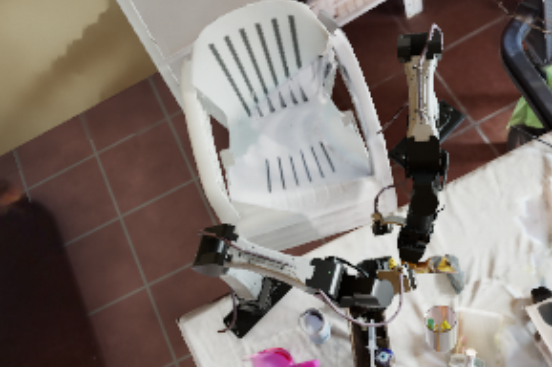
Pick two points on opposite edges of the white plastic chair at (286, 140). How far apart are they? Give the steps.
True size ≈ 73.2 cm
Endpoints: (245, 5), (317, 238)
Apparent size = √((317 - 245)² + (238 - 5)²) = 244 px
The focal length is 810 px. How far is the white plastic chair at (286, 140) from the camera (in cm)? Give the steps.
Depth = focal length · true size / apparent size = 810 · 73.2 / 244 = 243.0 cm
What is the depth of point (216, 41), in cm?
229.2
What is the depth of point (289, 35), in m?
2.31
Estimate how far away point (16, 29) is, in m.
2.89
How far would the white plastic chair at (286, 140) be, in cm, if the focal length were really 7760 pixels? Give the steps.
Depth = focal length · true size / apparent size = 7760 · 73.2 / 244 = 2328.0 cm
